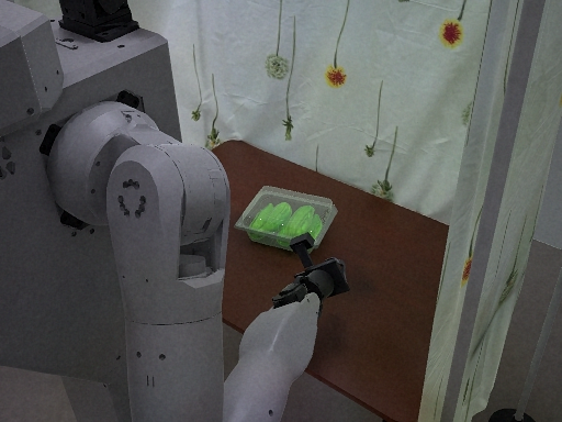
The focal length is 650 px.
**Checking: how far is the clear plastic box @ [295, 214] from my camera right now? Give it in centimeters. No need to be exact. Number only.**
160

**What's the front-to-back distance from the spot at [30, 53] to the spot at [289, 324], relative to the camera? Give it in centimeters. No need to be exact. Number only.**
42

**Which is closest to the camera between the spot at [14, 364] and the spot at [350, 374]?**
spot at [14, 364]

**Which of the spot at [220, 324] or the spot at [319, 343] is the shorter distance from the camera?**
spot at [220, 324]

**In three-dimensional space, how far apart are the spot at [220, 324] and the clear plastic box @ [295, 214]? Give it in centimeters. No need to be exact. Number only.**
86

